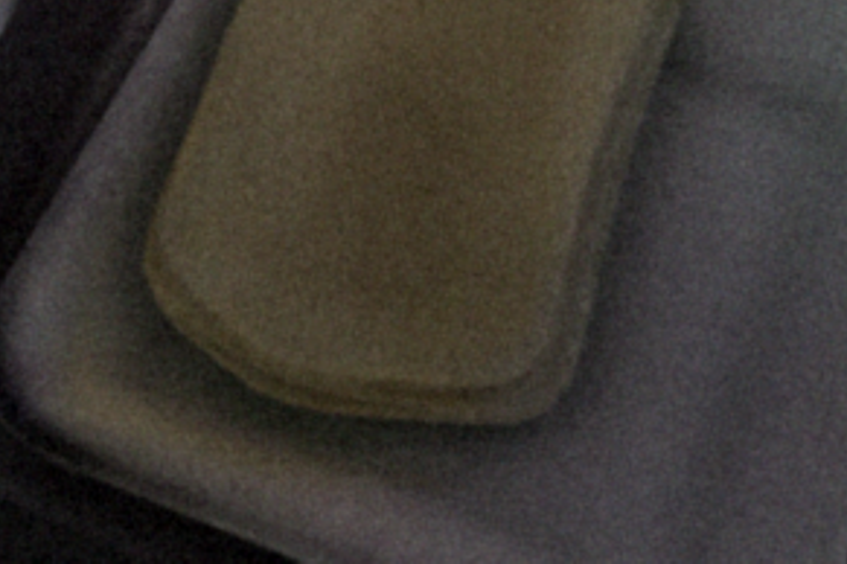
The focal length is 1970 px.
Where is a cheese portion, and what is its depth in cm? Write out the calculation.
Pixel: (400, 216)
Opposite edges: (218, 51), (614, 214)
Span in the image = sqrt((614 - 218)**2 + (214 - 51)**2) = 428 px
Actual span ~ 7.5 cm
Distance from the camera = focal length * actual span / span in the image = 1970 * 7.5 / 428 = 34.5 cm
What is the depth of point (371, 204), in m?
0.33
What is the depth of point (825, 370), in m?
0.33
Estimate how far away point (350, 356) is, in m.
0.32
